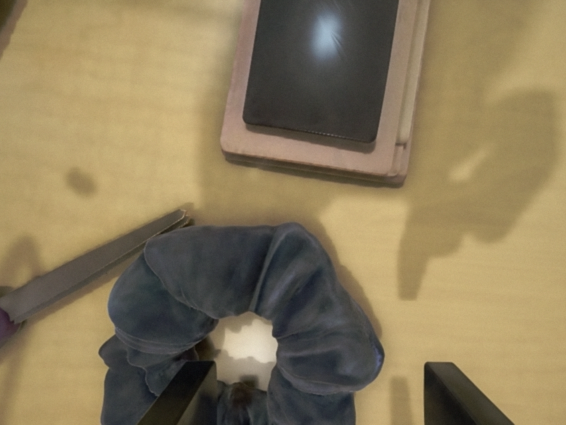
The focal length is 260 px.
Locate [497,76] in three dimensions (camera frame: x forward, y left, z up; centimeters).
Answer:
(10.1, -9.1, 5.7)

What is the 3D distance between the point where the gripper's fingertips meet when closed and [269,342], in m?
0.042

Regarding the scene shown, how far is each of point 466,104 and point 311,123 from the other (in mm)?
68

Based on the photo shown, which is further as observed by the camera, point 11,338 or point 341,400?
point 11,338

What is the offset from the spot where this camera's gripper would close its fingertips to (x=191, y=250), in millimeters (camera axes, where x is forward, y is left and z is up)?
(16, 38, 36)

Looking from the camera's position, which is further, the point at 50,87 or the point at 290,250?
the point at 50,87

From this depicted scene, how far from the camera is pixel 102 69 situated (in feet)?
0.387

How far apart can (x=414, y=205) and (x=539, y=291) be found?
0.062 metres

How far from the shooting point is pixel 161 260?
8.6 cm

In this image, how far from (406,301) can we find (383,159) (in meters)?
0.058

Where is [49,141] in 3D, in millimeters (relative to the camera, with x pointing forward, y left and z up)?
(119, 98, 30)

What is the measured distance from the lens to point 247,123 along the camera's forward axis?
101 millimetres

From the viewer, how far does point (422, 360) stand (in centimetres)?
10.1

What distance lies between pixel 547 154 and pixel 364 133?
0.080m

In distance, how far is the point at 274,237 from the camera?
3.78 inches

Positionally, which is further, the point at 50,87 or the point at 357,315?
the point at 50,87

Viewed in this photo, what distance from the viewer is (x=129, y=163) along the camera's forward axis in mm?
116

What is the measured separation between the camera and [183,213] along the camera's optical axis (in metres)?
0.106

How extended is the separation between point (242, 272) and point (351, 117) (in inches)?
2.62

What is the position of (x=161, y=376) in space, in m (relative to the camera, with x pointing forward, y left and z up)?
(0.089, 0.039, -0.053)

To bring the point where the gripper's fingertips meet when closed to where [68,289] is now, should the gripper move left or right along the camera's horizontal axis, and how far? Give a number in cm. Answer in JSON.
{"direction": "left", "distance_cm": 9.4}

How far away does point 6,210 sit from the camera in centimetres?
12.0

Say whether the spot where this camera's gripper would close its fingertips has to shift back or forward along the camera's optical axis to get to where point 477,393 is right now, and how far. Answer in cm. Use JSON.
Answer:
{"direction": "back", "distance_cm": 1.9}

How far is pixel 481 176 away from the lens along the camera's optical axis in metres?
0.101

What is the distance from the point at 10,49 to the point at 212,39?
0.087 m
